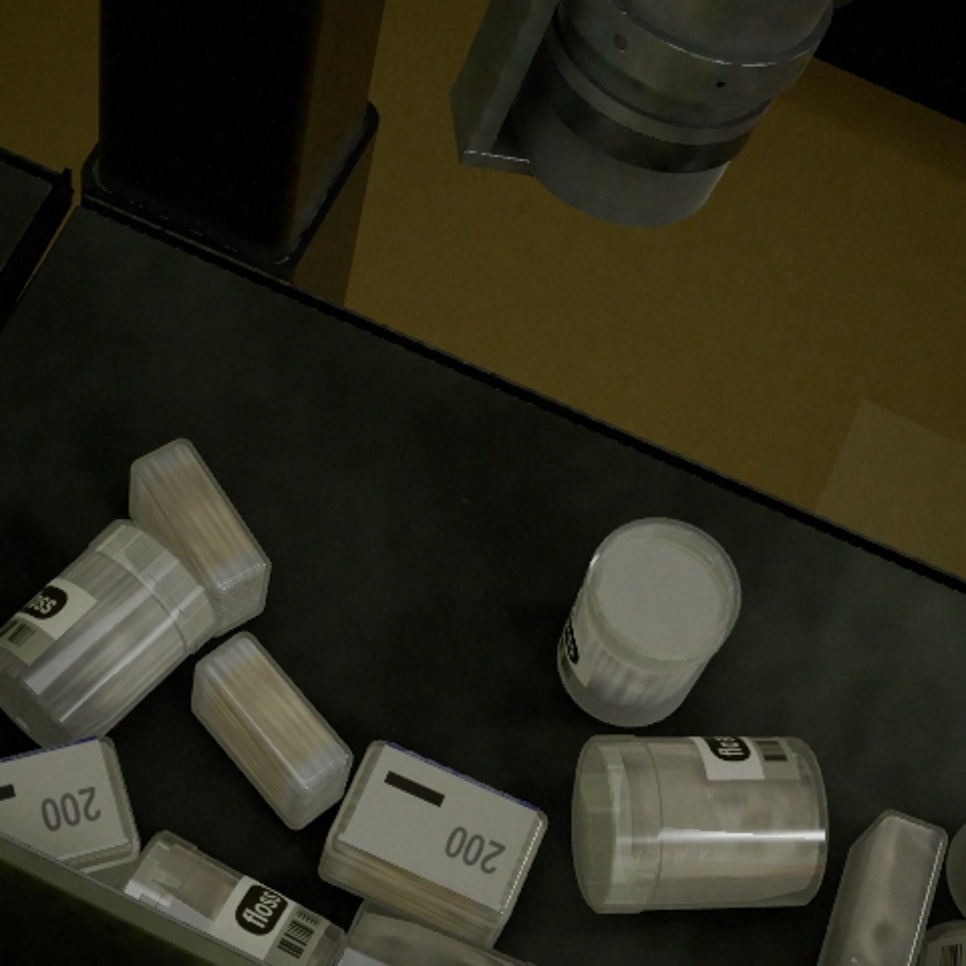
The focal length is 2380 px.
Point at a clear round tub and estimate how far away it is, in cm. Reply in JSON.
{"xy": [99, 640], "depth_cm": 94.3}
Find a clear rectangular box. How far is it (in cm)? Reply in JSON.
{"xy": [304, 747], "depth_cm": 94.4}
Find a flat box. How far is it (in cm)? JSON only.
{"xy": [878, 904], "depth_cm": 94.1}
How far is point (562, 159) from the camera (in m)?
0.762
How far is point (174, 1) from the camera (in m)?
1.382
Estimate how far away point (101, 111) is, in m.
1.520
